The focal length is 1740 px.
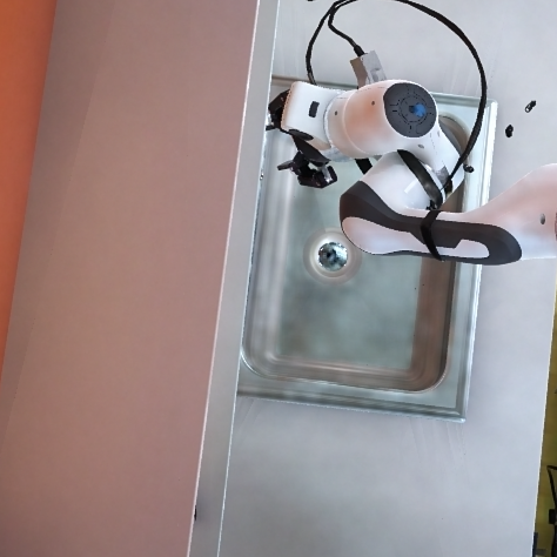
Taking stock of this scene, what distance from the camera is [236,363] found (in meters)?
2.019

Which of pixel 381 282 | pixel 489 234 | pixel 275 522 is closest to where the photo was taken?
pixel 489 234

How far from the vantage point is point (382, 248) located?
2.137m

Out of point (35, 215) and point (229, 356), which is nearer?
point (35, 215)

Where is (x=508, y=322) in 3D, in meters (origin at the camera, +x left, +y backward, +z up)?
(-0.335, -2.538, -0.064)

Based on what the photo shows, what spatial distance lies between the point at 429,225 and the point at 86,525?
670 mm

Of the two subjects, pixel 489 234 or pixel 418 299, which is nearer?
pixel 489 234

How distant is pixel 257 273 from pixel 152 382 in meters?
1.061

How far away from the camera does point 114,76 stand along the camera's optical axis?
1.638 m

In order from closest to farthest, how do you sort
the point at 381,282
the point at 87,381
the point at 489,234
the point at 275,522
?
the point at 87,381
the point at 489,234
the point at 275,522
the point at 381,282

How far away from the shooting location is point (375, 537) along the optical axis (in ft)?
8.173

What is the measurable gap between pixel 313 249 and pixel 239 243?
640mm

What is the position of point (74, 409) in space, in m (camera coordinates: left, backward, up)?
(0.185, -1.586, -0.119)

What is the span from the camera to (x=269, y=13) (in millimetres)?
2087

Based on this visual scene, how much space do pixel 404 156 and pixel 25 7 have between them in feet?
2.440

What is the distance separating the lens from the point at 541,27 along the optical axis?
260.8cm

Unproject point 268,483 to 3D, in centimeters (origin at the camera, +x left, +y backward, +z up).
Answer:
(1.4, -250.5, -29.4)

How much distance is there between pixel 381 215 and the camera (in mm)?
2105

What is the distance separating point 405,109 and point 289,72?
53.1 centimetres

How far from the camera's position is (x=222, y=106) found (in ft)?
5.336

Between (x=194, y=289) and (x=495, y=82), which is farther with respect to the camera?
(x=495, y=82)

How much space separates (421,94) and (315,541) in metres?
0.719

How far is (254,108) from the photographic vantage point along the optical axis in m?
2.069
